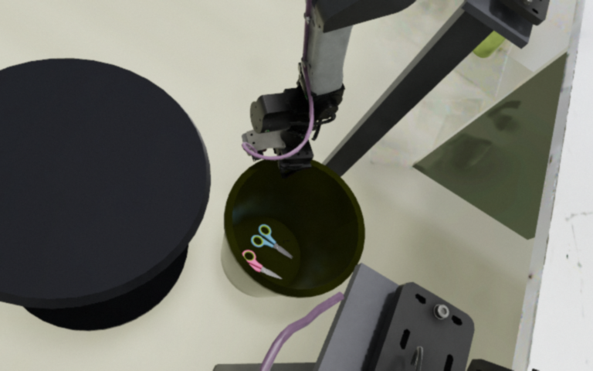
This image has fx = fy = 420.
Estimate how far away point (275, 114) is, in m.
0.71
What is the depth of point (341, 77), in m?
0.65
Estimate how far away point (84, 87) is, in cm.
65.7
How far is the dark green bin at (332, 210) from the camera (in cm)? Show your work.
Actual size ≈ 29.9 cm
Edge pixels: (223, 228), (365, 228)
Size in the image = 365 - 223 = 142 px
Depth = focal length × actual size / size in the image = 420 × 29.9 / 142 = 88.4 cm
